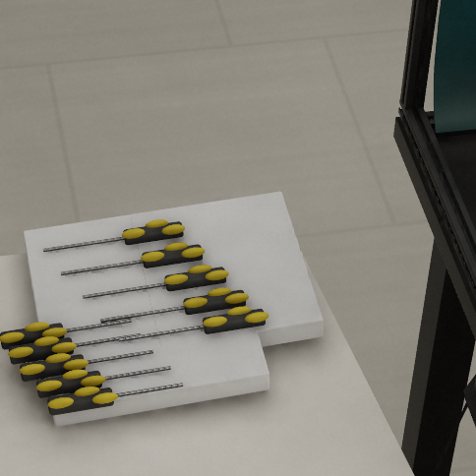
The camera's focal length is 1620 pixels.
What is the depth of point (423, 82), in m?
1.62
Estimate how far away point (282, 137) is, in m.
2.76
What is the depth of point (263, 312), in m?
1.43
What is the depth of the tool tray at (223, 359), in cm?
145.1
